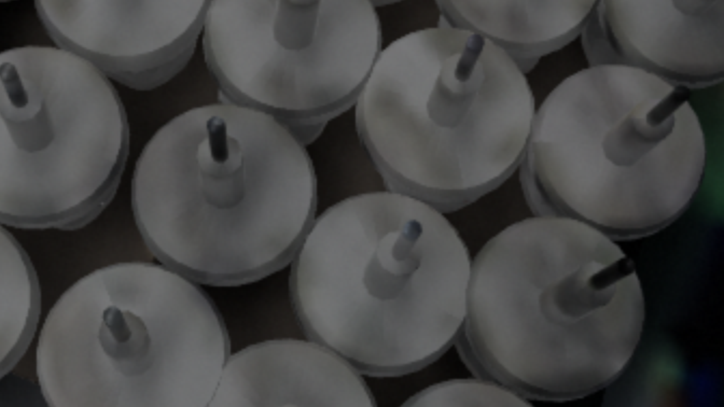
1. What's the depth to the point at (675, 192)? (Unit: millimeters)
272
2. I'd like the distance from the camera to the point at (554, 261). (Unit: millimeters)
264
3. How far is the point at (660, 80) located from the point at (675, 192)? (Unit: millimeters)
24
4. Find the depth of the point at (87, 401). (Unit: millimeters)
249
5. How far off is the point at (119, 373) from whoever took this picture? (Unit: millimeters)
250
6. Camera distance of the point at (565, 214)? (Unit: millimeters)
271
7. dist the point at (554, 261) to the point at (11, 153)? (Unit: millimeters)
107
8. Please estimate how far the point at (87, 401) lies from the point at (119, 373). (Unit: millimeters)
8
